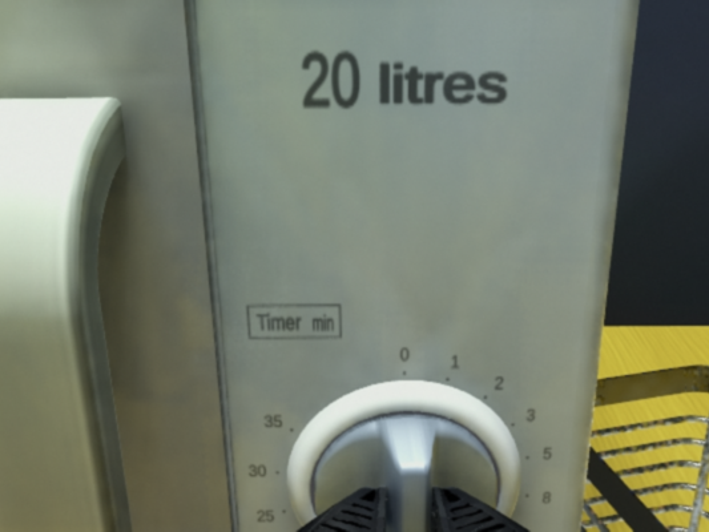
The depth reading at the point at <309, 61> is 142 millimeters.
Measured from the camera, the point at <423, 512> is 157 millimeters away.
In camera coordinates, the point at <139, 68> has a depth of 142 millimeters.
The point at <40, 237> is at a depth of 123 millimeters.
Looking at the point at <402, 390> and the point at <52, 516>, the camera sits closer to the point at <52, 516>.
